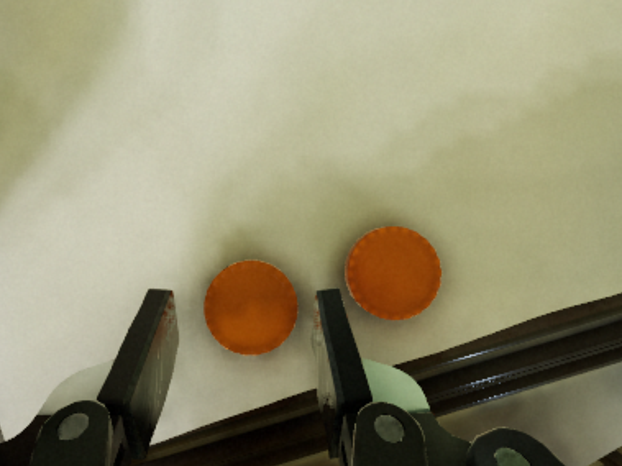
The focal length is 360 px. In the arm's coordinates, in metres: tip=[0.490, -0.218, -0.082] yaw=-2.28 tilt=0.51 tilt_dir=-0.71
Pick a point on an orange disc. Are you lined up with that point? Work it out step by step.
Orange disc: pixel (246, 324)
Going straight down, the gripper lands at: (246, 303)
Gap right in the picture ≈ -0.001 m
Gap up in the picture ≈ -0.007 m
Picture right, in the arm's axes = (cos(yaw), sin(yaw)) = (cos(-2.28), sin(-2.28)) = (-0.651, -0.759)
Picture up, in the arm's axes = (-sin(yaw), cos(yaw)) = (0.759, -0.651)
Move = gap right * picture right + gap up * picture up = -0.001 * (-0.651, -0.759) + (-0.007) * (0.759, -0.651) = (-0.005, 0.005) m
New position = tip + move = (0.490, -0.218) + (-0.005, 0.005) = (0.485, -0.213) m
Length of the move = sqrt((-0.005)^2 + 0.005^2) = 0.007 m
Lined up (within 0.02 m)? 0.007 < 0.02, so yes
